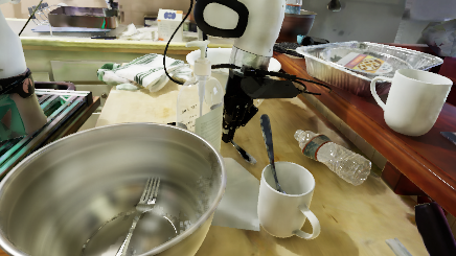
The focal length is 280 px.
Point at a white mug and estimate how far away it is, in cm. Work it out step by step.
Position in the image: (273, 210)
Endpoints: (288, 162), (288, 237)
Span in the image = 237 − 162 = 75 px
True span ≈ 11.5 cm
Distance from the camera = focal length × true span ÷ span in the image = 280 × 11.5 ÷ 75 = 42.9 cm
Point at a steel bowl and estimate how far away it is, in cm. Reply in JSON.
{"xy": [52, 222], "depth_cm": 37.9}
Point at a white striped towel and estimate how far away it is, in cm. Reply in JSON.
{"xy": [142, 72], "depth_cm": 90.8}
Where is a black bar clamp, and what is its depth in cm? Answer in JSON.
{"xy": [436, 230], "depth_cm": 37.3}
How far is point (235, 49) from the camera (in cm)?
57.8
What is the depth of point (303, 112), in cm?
89.7
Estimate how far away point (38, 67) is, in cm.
141.2
